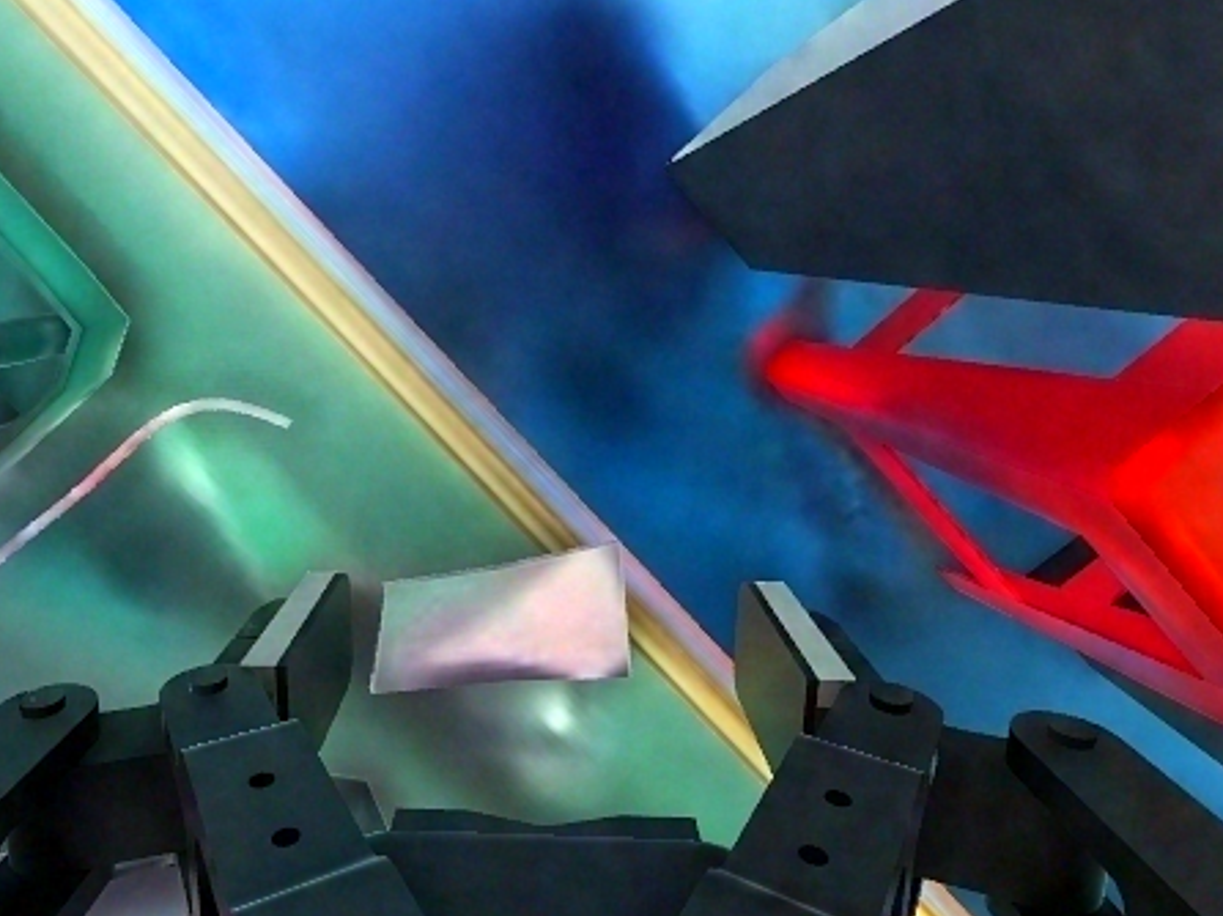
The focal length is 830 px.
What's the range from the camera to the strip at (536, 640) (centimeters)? 15.1 centimetres
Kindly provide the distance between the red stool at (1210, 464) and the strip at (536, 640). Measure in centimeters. 47.3 centimetres
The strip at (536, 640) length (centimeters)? 4.5 centimetres
